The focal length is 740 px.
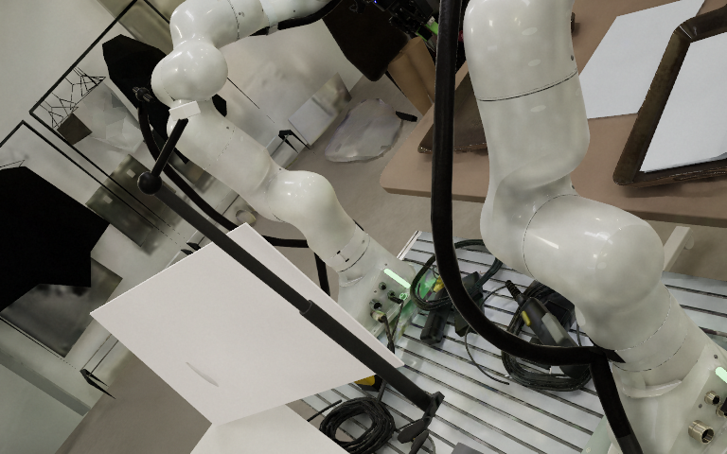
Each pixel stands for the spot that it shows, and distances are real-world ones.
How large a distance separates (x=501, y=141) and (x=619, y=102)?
2.119 feet

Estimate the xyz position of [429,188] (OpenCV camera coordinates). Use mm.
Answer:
(145, -85, 1640)

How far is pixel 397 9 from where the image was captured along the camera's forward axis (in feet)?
5.603

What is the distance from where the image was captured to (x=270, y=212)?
1.572 metres

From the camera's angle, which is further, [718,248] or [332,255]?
[718,248]

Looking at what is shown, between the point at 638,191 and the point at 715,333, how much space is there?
239mm

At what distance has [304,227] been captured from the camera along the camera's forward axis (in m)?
1.522

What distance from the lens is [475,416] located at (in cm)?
129.4

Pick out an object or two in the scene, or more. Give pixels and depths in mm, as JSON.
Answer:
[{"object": "handheld enabling switch", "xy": [536, 314], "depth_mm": 1275}]

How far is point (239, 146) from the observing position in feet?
4.807

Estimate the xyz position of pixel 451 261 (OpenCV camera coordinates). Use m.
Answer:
(0.095, 0.038, 0.811)

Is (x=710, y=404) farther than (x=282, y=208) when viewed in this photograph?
No

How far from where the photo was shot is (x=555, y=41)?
741 millimetres

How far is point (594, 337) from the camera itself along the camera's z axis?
0.898 metres

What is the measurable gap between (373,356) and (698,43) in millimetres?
775

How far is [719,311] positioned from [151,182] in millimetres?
849

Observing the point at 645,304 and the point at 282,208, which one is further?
the point at 282,208

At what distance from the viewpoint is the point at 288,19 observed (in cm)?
167.3
